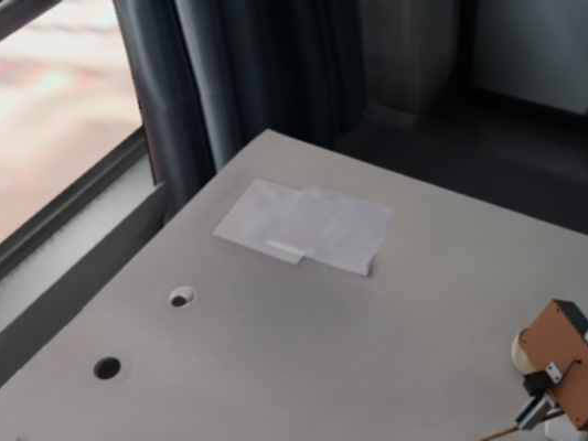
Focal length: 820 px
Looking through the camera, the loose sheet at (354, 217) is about 168 cm away.
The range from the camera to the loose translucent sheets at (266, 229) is 168 cm.
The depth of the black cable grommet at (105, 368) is 146 cm.
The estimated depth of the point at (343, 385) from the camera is 139 cm.
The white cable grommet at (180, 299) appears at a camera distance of 156 cm.
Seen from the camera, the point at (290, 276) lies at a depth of 158 cm.
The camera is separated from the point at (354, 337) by 146 cm.
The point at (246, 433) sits 133 cm from the camera.
